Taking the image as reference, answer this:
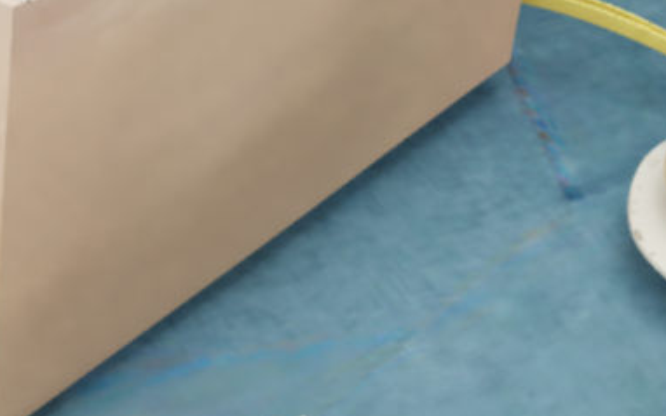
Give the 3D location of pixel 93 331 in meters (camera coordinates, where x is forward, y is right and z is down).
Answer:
(0.665, -0.065, 0.033)

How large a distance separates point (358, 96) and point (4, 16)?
180mm

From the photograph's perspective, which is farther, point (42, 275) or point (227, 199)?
point (227, 199)

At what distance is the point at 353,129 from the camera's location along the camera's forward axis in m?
0.723

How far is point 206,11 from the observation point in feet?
1.999

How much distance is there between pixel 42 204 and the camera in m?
0.605

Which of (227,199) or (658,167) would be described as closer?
(227,199)

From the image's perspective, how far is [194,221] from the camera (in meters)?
0.674

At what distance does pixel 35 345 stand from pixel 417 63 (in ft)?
0.519

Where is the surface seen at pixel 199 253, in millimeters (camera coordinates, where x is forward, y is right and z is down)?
(688, -37, 13)

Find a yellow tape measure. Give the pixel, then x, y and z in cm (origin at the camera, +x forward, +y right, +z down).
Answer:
(635, 25), at (78.4, 9.7, -5.9)

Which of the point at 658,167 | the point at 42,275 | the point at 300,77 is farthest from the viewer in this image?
the point at 658,167

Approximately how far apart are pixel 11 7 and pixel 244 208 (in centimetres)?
15.9

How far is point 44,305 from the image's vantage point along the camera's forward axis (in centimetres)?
63.5

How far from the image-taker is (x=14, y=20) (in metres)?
0.552

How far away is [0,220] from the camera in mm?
596

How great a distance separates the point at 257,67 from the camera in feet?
2.128
